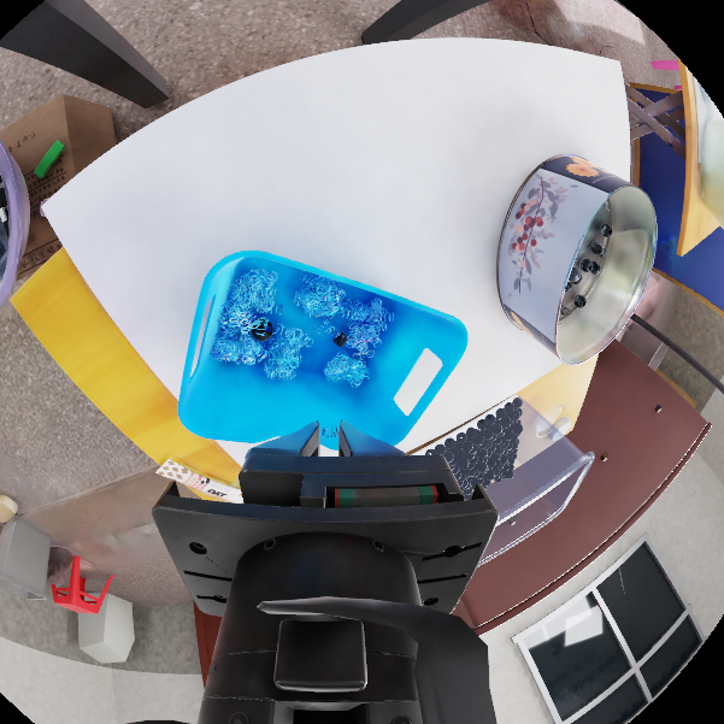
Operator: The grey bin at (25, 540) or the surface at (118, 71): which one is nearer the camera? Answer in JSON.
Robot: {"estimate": "surface at (118, 71)"}
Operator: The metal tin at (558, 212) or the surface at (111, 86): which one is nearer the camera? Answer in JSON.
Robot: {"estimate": "metal tin at (558, 212)"}
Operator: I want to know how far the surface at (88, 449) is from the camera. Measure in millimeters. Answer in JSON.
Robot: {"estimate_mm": 732}
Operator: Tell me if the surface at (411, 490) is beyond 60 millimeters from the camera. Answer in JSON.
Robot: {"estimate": true}
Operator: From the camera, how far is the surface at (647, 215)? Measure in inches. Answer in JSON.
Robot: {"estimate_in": 8.1}
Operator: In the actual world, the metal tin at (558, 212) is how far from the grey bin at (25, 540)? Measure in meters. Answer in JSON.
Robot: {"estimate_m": 1.948}
